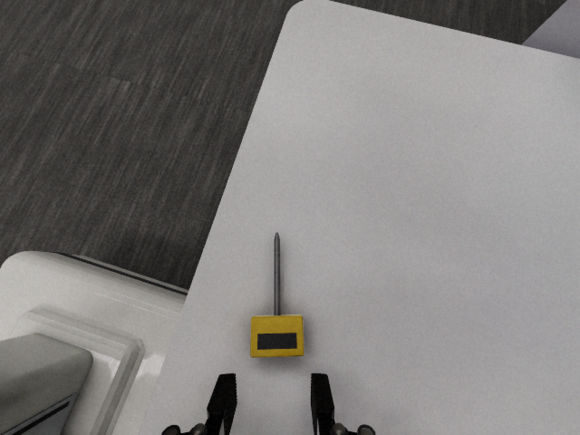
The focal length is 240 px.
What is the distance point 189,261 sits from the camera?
2.892ft

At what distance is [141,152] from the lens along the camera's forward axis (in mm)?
975

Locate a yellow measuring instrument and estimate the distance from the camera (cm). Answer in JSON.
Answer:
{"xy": [282, 334], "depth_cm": 13.6}

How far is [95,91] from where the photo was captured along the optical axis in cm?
103.5

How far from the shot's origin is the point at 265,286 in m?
0.157

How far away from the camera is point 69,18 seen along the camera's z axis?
112.1 cm

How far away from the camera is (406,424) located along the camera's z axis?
14.1 cm

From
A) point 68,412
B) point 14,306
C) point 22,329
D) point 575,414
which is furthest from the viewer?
point 14,306

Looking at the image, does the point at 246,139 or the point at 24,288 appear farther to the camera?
the point at 24,288

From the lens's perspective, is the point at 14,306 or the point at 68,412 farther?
the point at 14,306

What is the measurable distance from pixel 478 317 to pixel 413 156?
11.7 cm

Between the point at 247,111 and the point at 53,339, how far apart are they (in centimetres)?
93.2

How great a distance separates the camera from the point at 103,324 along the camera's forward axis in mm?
546

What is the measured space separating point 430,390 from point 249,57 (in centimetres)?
128.8

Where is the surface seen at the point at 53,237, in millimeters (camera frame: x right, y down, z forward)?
(-870, 75, 889)

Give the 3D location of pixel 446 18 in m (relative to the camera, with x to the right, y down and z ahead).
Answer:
(0.760, -0.967, 1.177)

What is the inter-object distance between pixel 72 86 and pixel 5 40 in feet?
1.354

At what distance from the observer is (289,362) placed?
14.7 centimetres
